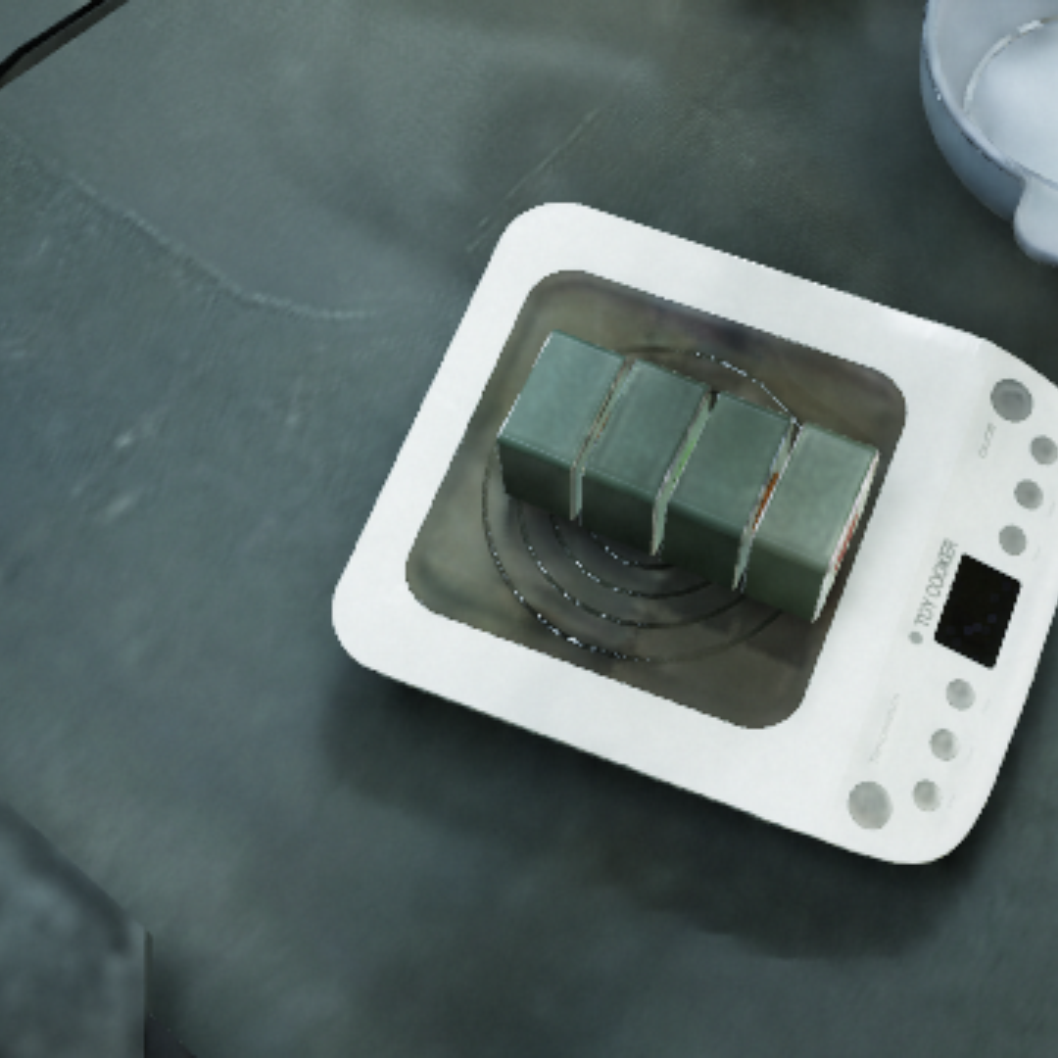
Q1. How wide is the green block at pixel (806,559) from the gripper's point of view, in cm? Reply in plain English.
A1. 2.2 centimetres, roughly.

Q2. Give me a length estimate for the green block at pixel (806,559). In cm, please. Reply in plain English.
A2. That's around 5.0 centimetres.

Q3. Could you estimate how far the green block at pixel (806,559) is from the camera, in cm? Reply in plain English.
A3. Around 51.9 centimetres.

